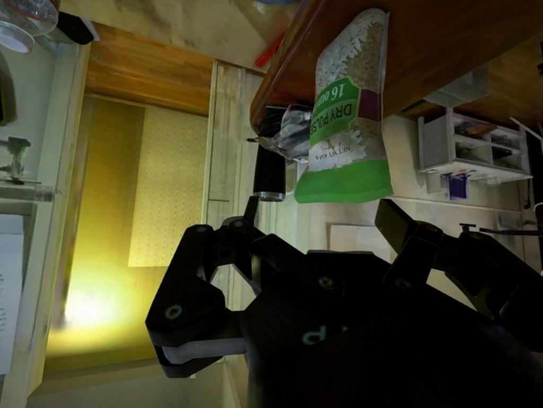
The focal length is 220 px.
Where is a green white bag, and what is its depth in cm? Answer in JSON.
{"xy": [345, 77], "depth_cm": 23.4}
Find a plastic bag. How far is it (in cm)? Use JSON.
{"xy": [299, 141], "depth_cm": 44.1}
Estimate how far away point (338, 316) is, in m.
0.070
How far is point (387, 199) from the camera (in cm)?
15.2
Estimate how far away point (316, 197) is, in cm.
28.0
